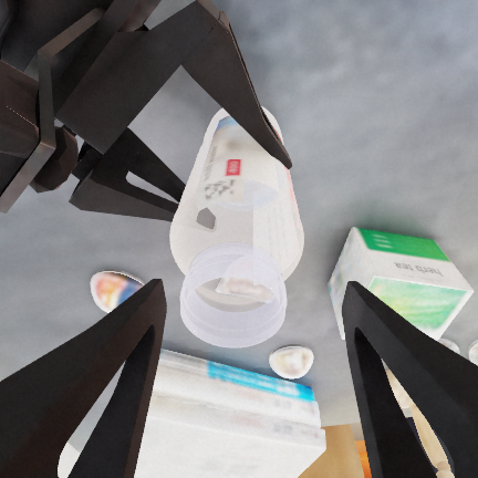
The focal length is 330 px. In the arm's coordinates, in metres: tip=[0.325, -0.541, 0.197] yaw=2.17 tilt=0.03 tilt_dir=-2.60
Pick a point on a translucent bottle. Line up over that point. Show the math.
Translucent bottle: pixel (238, 208)
Spot straight below the gripper: (254, 164)
Gap right in the image ≈ -0.006 m
Gap up in the image ≈ 0.019 m (measured in the arm's xy plane; from this camera angle, the point appears below the landing spot)
Image right, in the arm's axes = (cos(yaw), sin(yaw)) = (cos(2.17), sin(2.17)) = (-0.564, 0.826)
Image up, in the arm's axes = (-sin(yaw), cos(yaw)) = (-0.826, -0.564)
Move = gap right * image right + gap up * image up = -0.006 * (-0.564, 0.826) + 0.019 * (-0.826, -0.564) = (-0.012, -0.016) m
Target = tip + move = (0.325, -0.541) + (-0.012, -0.016) = (0.313, -0.557) m
Distance to move = sqrt((-0.012)^2 + (-0.016)^2) = 0.02000 m
Lined up to begin with (within 0.02 m)? 0.02000 >= 0.02, so no
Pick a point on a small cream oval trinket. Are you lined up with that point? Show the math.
Small cream oval trinket: pixel (284, 365)
Spot straight below the gripper: (254, 164)
Gap right in the image ≈ 0.046 m
Gap up in the image ≈ -0.296 m
Image right, in the arm's axes = (cos(yaw), sin(yaw)) = (cos(2.17), sin(2.17)) = (-0.564, 0.826)
Image up, in the arm's axes = (-sin(yaw), cos(yaw)) = (-0.826, -0.564)
Move = gap right * image right + gap up * image up = 0.046 * (-0.564, 0.826) + (-0.296) * (-0.826, -0.564) = (0.219, 0.205) m
Target = tip + move = (0.325, -0.541) + (0.219, 0.205) = (0.544, -0.336) m
Distance to move = sqrt(0.219^2 + 0.205^2) = 0.300 m
Lined up (within 0.02 m)? 0.300 >= 0.02, so no
